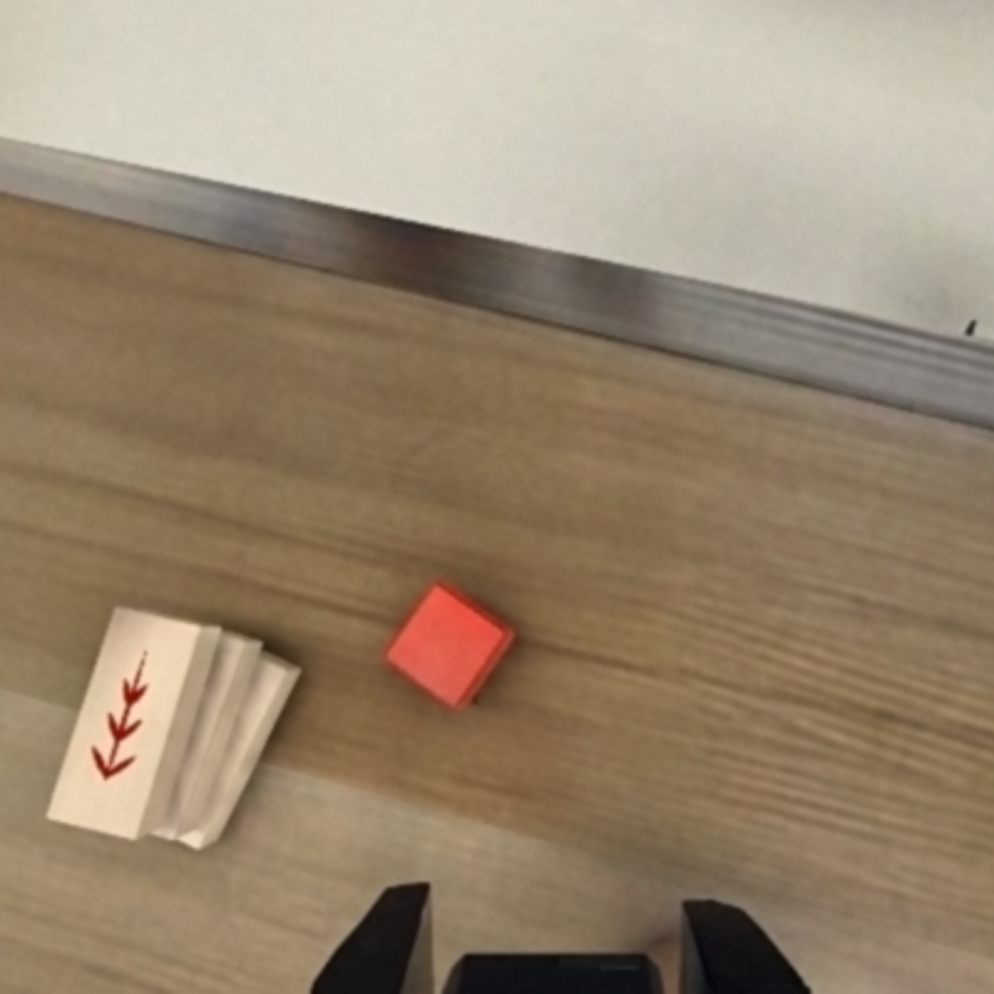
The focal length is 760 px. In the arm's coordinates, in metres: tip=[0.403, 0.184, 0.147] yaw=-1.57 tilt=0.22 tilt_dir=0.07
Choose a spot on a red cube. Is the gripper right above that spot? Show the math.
Red cube: at (465, 642)
Where the gripper would land: (566, 838)
Gap right in the image ≈ -0.031 m
Gap up in the image ≈ 0.064 m
Image right, in the arm's axes = (cos(yaw), sin(yaw)) = (cos(-1.57), sin(-1.57)) = (0.001, -1.000)
Image up, in the arm's axes = (-sin(yaw), cos(yaw)) = (1.000, 0.001)
Move = gap right × image right + gap up × image up = -0.031 × (0.001, -1.000) + 0.064 × (1.000, 0.001) = (0.064, 0.031) m
New position = tip + move = (0.403, 0.184) + (0.064, 0.031) = (0.467, 0.215) m
Length of the move = √(0.064² + 0.031²) = 0.071 m
Lined up (within 0.02 m)? 0.071 ≥ 0.02, so no
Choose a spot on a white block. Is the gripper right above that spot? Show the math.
White block: at (123, 694)
Where the gripper would land: (566, 838)
Gap right in the image ≈ -0.129 m
Gap up in the image ≈ 0.049 m
Image right, in the arm's axes = (cos(yaw), sin(yaw)) = (cos(-1.57), sin(-1.57)) = (0.001, -1.000)
Image up, in the arm's axes = (-sin(yaw), cos(yaw)) = (1.000, 0.001)
Move = gap right × image right + gap up × image up = -0.129 × (0.001, -1.000) + 0.049 × (1.000, 0.001) = (0.049, 0.129) m
New position = tip + move = (0.403, 0.184) + (0.049, 0.129) = (0.452, 0.313) m
Length of the move = √(0.049² + 0.129²) = 0.138 m
Lined up (within 0.02 m)? 0.138 ≥ 0.02, so no
